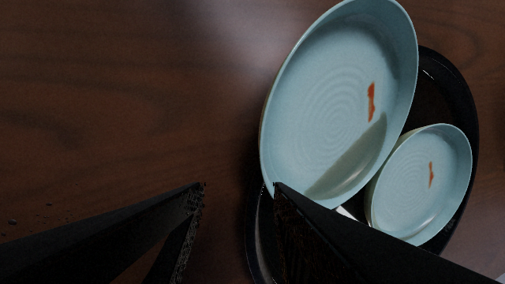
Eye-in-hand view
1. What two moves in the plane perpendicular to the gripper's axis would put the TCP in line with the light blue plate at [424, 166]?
Move the gripper 0.256 m to the right and 0.048 m down.
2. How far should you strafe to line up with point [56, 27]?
Something like 0.125 m to the left.
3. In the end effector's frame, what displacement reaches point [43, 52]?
In the end effector's own frame, reaching point [43, 52] takes a move of 0.134 m to the left, 0.078 m up and 0.046 m forward.
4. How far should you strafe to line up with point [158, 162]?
Something like 0.075 m to the left.
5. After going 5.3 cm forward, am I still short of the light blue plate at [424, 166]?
yes
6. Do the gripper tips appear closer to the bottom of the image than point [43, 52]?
Yes.
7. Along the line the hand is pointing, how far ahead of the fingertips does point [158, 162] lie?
0.052 m forward.
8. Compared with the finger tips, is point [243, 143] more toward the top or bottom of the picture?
Point [243, 143] is nearer the top of the picture than the finger tips.
